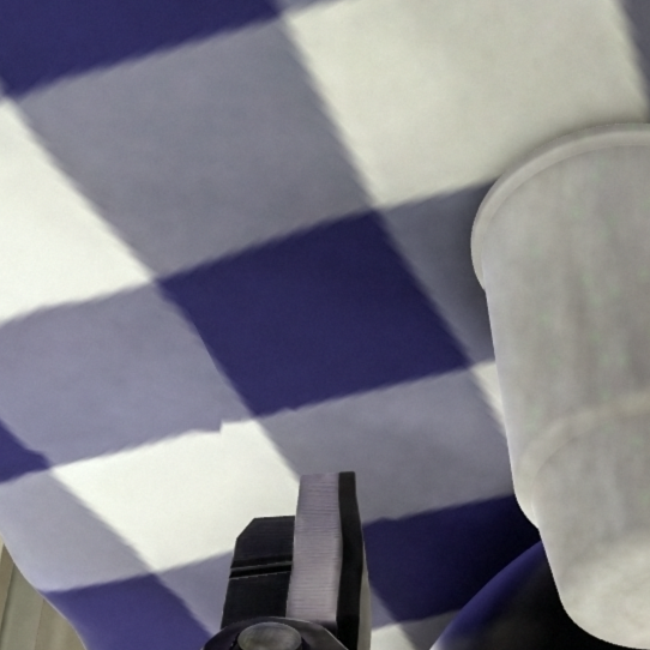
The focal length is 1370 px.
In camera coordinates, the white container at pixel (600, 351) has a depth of 184 mm.
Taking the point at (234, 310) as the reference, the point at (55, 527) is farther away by 48 mm.
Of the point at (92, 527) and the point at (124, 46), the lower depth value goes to the point at (124, 46).
